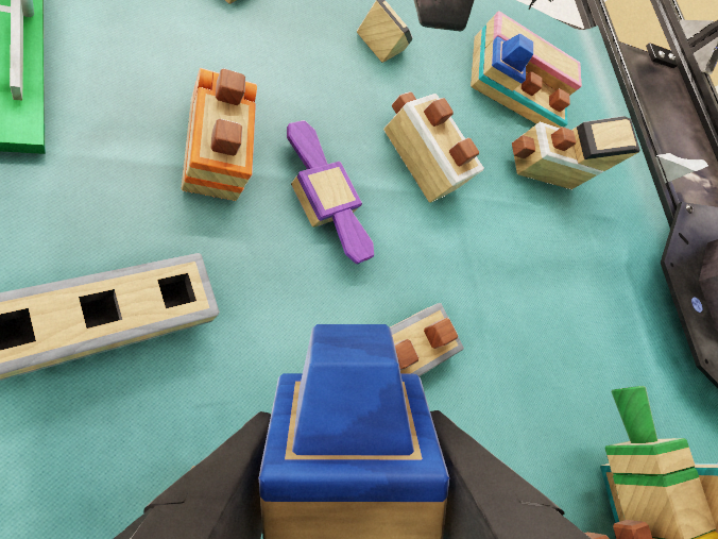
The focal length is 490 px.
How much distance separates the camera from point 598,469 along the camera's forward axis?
339mm

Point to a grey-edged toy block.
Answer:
(9,326)

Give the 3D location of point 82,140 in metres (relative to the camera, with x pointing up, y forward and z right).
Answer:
(0.067, 0.245, -0.145)

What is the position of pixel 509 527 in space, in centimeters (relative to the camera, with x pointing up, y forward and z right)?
(-3.6, 6.9, 2.1)

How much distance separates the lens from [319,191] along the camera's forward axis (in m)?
0.285

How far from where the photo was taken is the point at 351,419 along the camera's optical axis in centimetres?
8.3

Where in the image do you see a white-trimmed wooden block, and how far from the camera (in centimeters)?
(553,147), 38.4 centimeters

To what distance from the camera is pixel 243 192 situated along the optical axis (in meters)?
0.279

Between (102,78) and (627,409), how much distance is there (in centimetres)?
35.7

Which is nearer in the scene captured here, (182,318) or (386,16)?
(182,318)

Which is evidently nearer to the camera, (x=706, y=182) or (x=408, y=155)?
(x=408, y=155)

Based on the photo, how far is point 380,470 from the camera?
0.267ft

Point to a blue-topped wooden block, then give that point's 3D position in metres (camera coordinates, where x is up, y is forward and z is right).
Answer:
(376, 443), at (-0.030, 0.084, 0.003)

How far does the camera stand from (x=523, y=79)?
0.397 metres

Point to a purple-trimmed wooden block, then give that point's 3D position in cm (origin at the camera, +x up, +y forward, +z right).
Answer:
[326,188], at (4.9, 28.8, -2.0)

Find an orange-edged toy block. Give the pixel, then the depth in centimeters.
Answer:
[211,170], 24.3 centimeters

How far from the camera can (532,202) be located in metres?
0.401

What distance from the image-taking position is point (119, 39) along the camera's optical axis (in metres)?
0.273

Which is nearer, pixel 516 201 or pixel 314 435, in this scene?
pixel 314 435

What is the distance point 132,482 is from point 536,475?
237 mm

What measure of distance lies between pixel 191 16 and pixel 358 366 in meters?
0.303

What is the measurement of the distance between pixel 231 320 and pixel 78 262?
7.8cm
